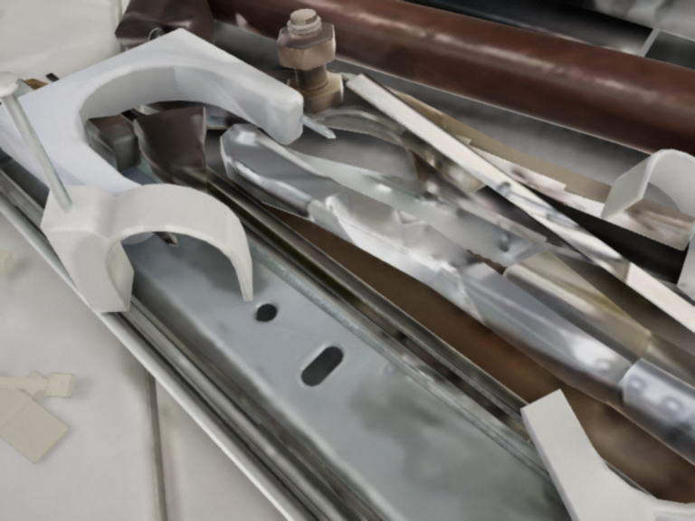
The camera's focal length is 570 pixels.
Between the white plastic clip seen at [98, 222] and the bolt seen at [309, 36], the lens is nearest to the white plastic clip.
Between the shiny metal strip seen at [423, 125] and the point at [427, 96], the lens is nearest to the shiny metal strip seen at [423, 125].
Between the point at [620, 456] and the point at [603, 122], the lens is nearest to the point at [620, 456].
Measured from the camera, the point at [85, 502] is 4.2 inches away.
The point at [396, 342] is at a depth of 4.3 inches.
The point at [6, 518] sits 4.2 inches from the camera.
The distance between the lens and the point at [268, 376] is 4.2 inches.
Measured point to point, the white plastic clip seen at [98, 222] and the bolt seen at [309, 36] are 2.9 inches apart.
